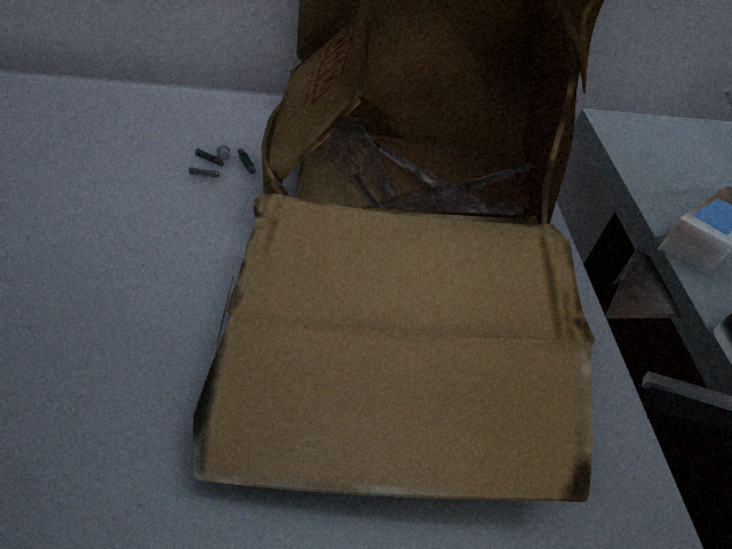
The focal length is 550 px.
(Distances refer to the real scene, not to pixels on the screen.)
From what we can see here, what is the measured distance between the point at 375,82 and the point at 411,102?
0.029m

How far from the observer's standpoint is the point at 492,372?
0.242m

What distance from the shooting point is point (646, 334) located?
21.85 inches

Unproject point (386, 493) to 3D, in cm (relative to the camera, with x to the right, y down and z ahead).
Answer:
(0.8, 8.3, 21.0)

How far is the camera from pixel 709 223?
344 millimetres

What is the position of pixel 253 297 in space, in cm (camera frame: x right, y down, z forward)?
(-5.2, 1.1, 25.6)

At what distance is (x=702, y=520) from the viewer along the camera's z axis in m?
0.449

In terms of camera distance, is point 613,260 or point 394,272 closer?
point 394,272

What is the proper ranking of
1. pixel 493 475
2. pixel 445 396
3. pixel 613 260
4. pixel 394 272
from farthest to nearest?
pixel 613 260 > pixel 394 272 > pixel 445 396 > pixel 493 475

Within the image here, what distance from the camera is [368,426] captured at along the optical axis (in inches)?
8.94

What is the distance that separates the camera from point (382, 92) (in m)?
0.401

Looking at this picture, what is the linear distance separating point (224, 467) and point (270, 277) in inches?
3.45

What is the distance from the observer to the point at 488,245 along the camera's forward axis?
27.8 centimetres

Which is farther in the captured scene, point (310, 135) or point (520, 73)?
point (520, 73)

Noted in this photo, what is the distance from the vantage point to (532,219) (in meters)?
0.280

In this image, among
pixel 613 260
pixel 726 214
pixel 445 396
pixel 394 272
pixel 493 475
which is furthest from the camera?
pixel 613 260

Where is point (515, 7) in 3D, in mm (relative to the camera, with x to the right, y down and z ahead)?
(93, -166, 344)

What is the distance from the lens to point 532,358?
245mm

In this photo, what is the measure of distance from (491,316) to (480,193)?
15.1cm

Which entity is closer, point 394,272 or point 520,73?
point 394,272

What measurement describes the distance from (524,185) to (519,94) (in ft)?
0.210

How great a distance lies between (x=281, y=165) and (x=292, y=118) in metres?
0.037

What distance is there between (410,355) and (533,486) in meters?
0.073
